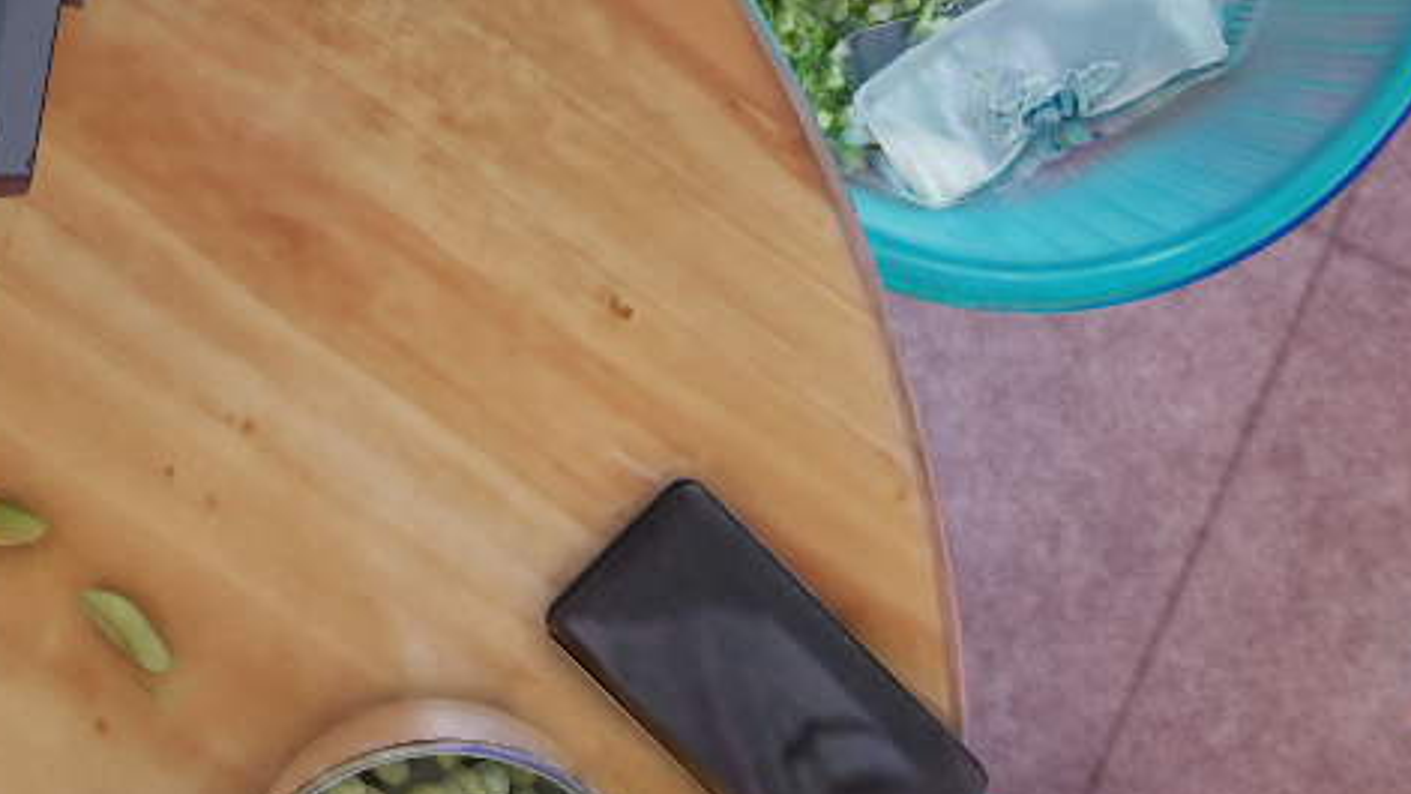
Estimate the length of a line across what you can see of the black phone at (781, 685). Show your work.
Physical size ≈ 7.7 cm
Edge pixels: (689, 778), (844, 623)
Apparent size = √((844 − 689)² + (778 − 623)²) = 219 px
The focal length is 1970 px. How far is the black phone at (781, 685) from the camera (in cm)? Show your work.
Depth = focal length × physical size ÷ apparent size = 1970 × 7.7 ÷ 219 = 69.3 cm
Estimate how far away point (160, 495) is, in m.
0.686
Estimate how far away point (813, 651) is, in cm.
69.7
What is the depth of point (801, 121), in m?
0.705
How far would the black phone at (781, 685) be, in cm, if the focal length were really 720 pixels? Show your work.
Depth = focal length × physical size ÷ apparent size = 720 × 7.7 ÷ 219 = 25.3 cm
